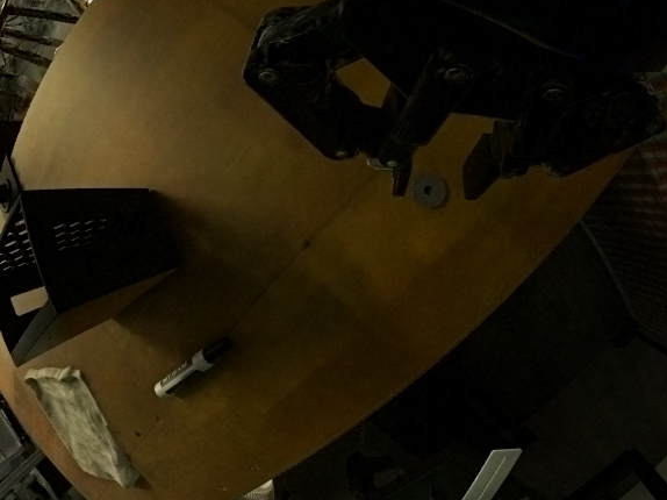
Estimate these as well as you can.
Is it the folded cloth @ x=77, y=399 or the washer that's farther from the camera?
folded cloth
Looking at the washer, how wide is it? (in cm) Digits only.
2.6
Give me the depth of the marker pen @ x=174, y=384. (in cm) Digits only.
24.2
